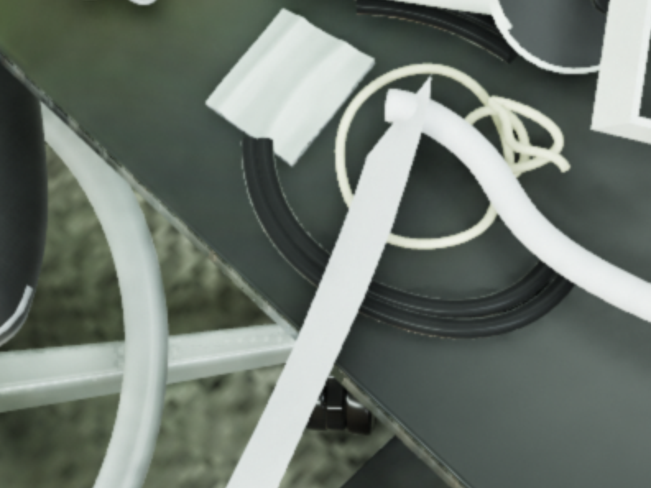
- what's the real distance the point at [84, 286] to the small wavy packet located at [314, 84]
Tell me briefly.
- It's about 0.93 m.
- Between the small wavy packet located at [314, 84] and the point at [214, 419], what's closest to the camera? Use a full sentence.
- The small wavy packet located at [314, 84] is nearer the lens.
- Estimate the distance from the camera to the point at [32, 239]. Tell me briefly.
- 0.62 m, roughly.
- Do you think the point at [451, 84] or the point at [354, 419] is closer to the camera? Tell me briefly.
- Going with the point at [451, 84].
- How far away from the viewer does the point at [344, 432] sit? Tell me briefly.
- About 1.34 m.
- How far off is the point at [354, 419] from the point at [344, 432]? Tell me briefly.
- It comes to 0.05 m.
